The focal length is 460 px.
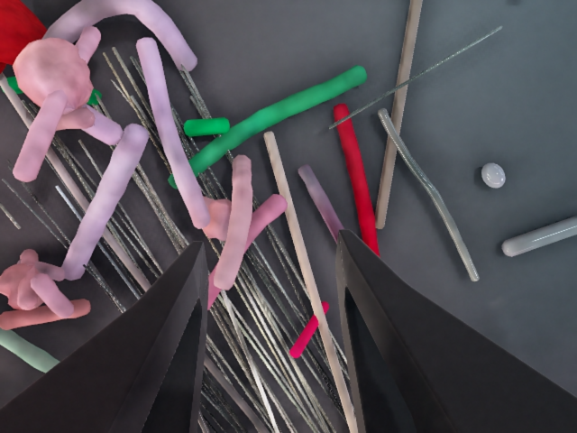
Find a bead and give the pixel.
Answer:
(489, 170)

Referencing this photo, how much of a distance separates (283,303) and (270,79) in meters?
0.095

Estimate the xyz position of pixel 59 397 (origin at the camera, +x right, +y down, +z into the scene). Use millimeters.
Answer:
(-30, 24, 60)

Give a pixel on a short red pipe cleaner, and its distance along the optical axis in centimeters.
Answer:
[368,239], 19.1 centimeters

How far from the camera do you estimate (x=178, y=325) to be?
88 millimetres

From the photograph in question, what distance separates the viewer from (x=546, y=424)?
5.1 centimetres

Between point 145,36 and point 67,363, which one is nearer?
point 67,363

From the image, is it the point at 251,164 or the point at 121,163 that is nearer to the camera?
the point at 121,163

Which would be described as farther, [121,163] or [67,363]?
[121,163]

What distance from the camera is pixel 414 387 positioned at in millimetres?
63

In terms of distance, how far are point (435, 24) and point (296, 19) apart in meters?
0.056

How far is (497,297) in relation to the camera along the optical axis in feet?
0.670

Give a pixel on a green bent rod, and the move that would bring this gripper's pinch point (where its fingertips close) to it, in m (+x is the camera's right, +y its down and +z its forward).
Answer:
(358, 74), offset (0.032, -0.065, 0.057)

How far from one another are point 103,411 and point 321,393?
16.6cm

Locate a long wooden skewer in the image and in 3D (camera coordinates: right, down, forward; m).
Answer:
[414, 18], at (0.049, -0.077, 0.177)

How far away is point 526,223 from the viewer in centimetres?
19.9

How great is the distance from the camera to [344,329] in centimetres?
11.1

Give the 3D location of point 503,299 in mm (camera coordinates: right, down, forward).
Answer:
(97, 37, 204)

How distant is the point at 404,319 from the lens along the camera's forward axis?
0.238 feet

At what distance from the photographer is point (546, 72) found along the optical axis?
187 mm

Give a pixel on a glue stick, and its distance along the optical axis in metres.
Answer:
[550,231], 0.192 metres

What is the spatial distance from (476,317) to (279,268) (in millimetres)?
92
